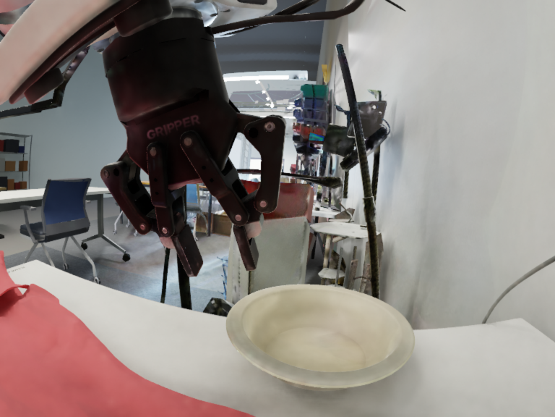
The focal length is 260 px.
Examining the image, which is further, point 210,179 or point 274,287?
point 274,287

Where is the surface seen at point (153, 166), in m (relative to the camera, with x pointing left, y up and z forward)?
(0.078, 0.026, 0.148)

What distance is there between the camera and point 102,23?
0.184 ft

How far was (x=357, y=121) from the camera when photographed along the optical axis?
24.80 inches

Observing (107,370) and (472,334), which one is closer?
(107,370)

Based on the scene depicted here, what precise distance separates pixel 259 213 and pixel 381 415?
167 millimetres

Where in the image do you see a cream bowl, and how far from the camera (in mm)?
[275, 323], 242 mm

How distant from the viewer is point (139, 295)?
5.357ft

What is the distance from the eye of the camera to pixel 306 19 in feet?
0.39

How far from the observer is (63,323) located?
0.511ft

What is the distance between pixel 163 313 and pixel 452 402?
28.8 centimetres

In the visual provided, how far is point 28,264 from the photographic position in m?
0.27

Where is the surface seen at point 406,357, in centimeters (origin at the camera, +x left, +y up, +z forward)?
(-9.0, -10.4, 14.3)

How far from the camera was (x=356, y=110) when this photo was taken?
24.76 inches

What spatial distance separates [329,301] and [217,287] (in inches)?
74.40

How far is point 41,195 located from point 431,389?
6.719ft

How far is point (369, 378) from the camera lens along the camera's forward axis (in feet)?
0.41

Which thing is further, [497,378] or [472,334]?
[472,334]
